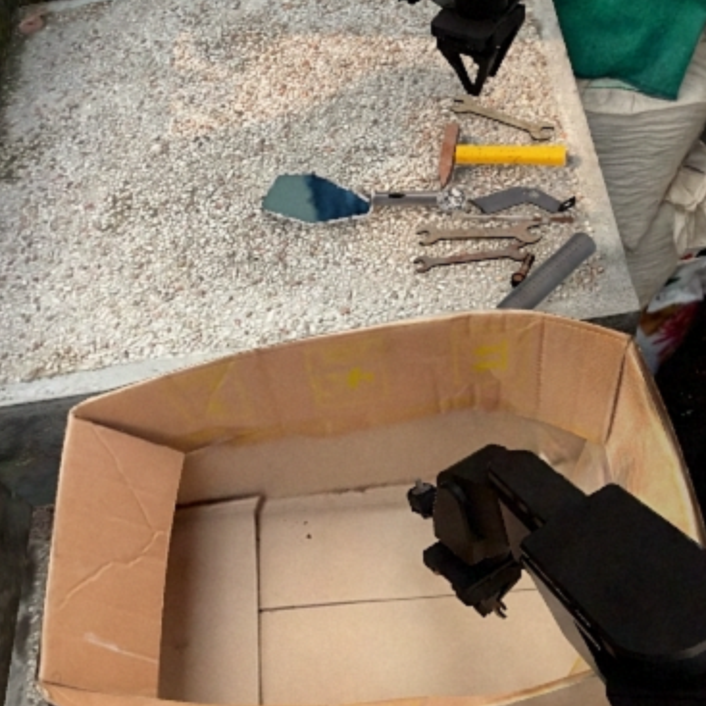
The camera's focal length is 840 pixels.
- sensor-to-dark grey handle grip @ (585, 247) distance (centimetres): 87.0
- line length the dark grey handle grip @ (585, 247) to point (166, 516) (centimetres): 51.4
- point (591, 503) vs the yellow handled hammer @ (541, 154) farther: yellow handled hammer @ (541, 154)
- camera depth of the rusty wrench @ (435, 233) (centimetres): 94.0
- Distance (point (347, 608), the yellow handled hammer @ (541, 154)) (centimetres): 56.0
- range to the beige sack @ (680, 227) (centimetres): 147.6
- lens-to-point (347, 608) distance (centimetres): 94.5
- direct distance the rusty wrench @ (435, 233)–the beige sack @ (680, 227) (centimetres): 72.0
